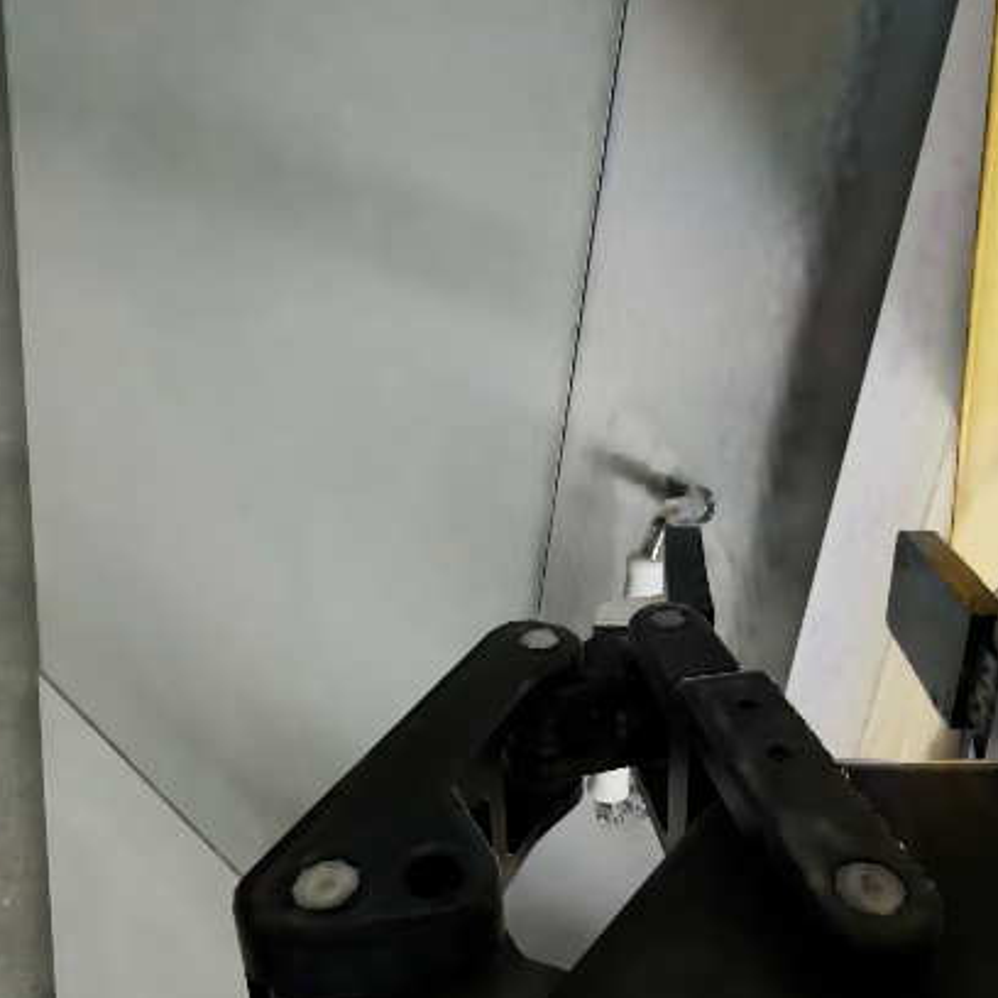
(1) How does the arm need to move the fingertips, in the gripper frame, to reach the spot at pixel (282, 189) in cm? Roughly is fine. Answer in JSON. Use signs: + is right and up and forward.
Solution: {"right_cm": -22, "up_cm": 7, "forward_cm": 33}
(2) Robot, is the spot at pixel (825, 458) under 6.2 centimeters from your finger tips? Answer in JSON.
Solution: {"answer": false}
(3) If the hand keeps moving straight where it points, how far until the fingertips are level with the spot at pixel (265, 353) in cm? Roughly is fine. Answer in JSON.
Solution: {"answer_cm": 33}
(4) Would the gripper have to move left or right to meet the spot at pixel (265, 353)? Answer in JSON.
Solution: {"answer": "left"}
